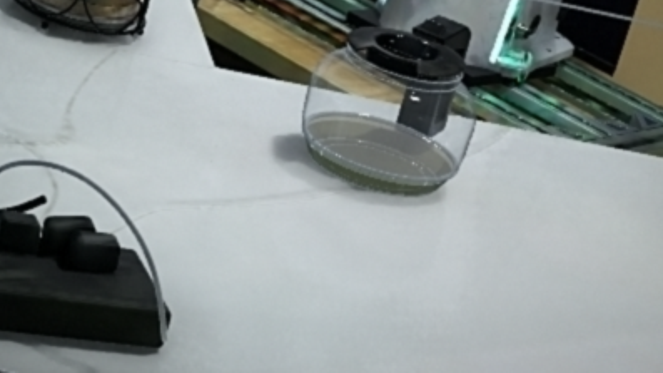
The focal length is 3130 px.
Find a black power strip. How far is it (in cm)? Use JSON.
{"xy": [72, 266], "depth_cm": 198.1}
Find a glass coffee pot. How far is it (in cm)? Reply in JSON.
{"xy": [418, 132], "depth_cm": 229.8}
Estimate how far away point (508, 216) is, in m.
2.349
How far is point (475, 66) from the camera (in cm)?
319.3
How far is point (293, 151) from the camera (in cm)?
236.5
